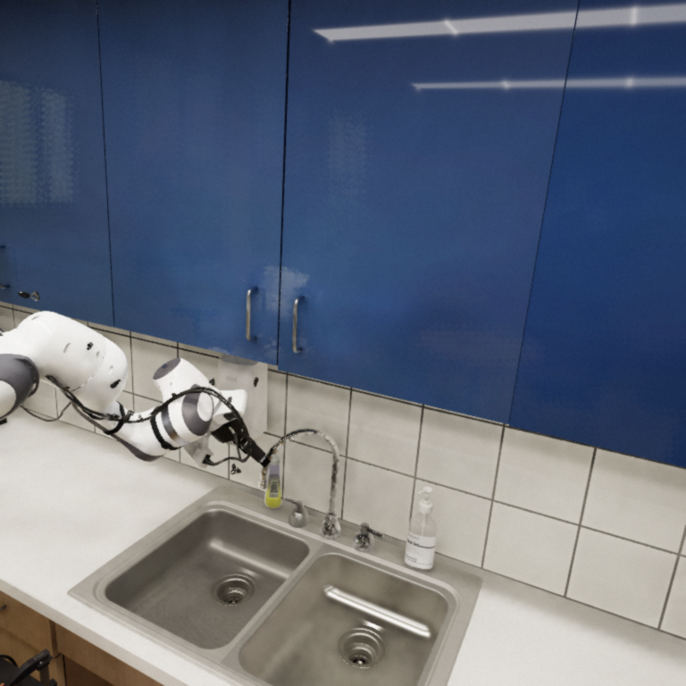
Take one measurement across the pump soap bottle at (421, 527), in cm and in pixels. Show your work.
Physical span: about 7.3 cm
Endpoints: (408, 526), (437, 529)
Span in the image = sqrt((437 - 408)^2 + (529 - 526)^2) = 29 px
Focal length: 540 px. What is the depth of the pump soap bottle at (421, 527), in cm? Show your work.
Distance = focal length * physical span / span in the image = 540 * 7.3 / 29 = 135.9 cm
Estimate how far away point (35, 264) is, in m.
1.353
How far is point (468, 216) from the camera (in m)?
0.856
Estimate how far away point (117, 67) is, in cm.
110.3
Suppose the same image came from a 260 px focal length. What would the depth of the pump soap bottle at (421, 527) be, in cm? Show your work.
Distance = focal length * physical span / span in the image = 260 * 7.3 / 29 = 65.4 cm
